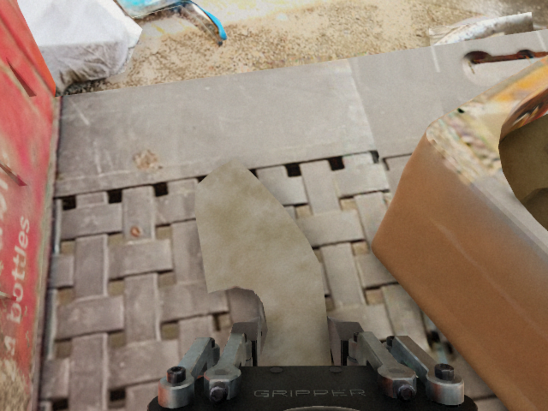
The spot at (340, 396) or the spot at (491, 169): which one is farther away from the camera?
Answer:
The spot at (491, 169)
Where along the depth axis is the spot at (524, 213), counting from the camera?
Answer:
Approximately 13.3 cm
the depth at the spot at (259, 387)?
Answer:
Approximately 11.9 cm
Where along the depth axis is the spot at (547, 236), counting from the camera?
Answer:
Approximately 13.0 cm
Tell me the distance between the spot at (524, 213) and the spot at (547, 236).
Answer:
Approximately 1.0 cm
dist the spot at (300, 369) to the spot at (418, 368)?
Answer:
Approximately 3.8 cm
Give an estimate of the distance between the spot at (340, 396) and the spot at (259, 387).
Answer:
Approximately 2.5 cm
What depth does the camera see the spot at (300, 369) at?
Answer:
Approximately 13.1 cm
